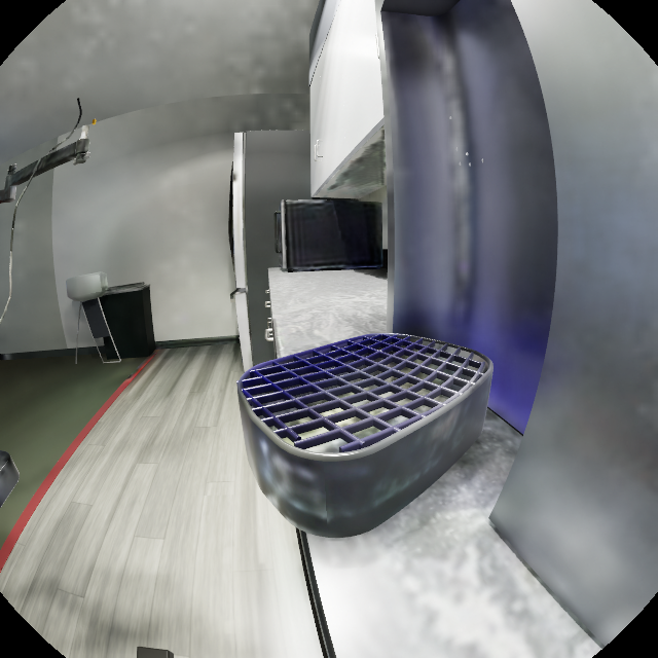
Is the camera closer to pixel (312, 609) than to pixel (294, 436)?
Answer:
Nope
how far away is pixel (141, 508) from the camera in this shot
Report lengths in cm. Roughly is fine.
Answer:
Around 85 centimetres
Pixel (284, 431) closer than 5.4 centimetres to the lens?
Answer:
Nope
In the actual world, pixel (389, 50) is how far from pixel (312, 609)? Report lengths in cm. Roughly is fine.
Answer:
Around 109 centimetres
